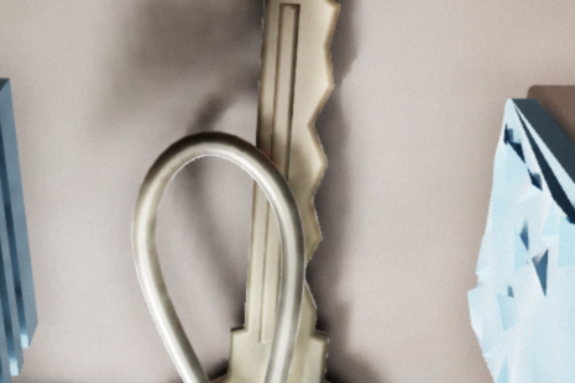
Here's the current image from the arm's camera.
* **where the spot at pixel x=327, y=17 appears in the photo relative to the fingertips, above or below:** above
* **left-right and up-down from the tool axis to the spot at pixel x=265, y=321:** right 0.2 cm; down 1.7 cm
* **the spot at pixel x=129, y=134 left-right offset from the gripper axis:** left 1.2 cm
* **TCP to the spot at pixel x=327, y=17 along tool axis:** 1.7 cm
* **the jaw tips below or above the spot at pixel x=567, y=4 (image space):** below
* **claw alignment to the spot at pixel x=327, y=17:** right 0.8 cm; up 1.3 cm
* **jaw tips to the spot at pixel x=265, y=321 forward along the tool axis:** 0.8 cm
